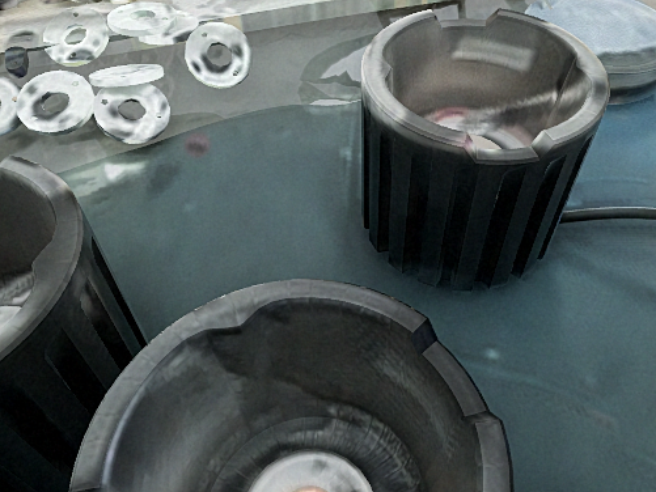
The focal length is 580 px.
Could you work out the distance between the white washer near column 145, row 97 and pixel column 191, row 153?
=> Roughly 2.6 centimetres in a straight line.
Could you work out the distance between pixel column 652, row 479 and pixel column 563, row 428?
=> Roughly 2.1 centimetres in a straight line.
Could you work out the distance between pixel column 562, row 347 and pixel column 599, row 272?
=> Roughly 3.0 centimetres in a straight line.
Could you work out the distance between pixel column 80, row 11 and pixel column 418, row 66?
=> Roughly 14.4 centimetres in a straight line.
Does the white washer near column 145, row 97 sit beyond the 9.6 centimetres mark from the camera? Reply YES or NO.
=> YES
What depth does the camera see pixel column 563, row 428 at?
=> It's 14.0 centimetres away.
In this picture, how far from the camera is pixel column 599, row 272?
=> Maybe 16.8 centimetres.
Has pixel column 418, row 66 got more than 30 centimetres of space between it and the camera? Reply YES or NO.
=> NO
